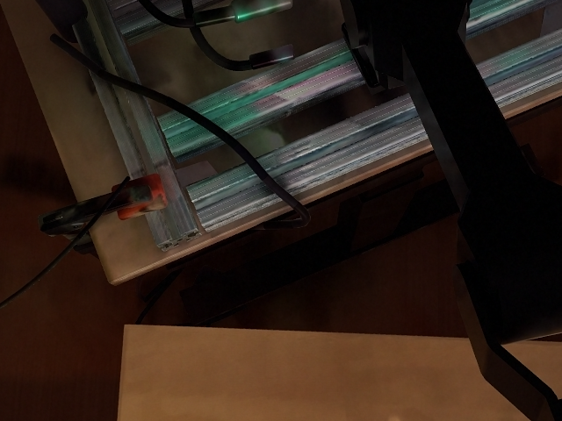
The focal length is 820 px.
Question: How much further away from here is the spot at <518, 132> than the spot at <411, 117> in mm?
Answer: About 786 millimetres

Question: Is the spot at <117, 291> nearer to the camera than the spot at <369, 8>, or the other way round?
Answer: The spot at <369, 8>

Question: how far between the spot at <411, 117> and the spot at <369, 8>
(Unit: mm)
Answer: About 179 millimetres

